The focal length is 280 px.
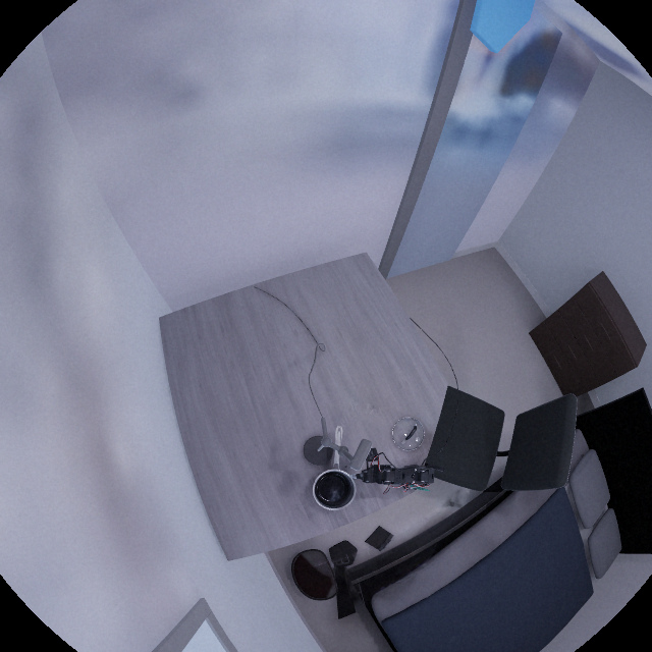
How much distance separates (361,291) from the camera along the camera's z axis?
1.408 metres

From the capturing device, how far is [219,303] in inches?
51.81

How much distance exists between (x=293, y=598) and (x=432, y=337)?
2.184 m

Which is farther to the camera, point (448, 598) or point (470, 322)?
point (470, 322)

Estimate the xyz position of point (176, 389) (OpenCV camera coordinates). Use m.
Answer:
(-0.652, 0.278, 1.095)

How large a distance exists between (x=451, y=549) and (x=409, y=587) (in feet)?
1.066

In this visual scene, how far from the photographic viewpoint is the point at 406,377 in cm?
120.9

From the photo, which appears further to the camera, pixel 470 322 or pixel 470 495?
pixel 470 322

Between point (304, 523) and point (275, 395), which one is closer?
point (304, 523)

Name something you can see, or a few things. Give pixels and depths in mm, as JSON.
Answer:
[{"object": "glass lid", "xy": [413, 439], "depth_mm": 1056}, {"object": "dark basket", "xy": [307, 566], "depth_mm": 1228}, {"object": "saucepan", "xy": [340, 483], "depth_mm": 975}]

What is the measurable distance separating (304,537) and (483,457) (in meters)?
1.010

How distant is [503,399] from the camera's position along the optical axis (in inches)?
76.52

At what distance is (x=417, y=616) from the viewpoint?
893 millimetres

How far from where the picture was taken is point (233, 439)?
1.026 meters

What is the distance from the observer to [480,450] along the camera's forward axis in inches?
49.62

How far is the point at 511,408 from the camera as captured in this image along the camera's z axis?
6.273ft

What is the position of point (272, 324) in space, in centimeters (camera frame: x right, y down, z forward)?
(-24.6, -0.7, 128.3)

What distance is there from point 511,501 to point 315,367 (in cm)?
152.8
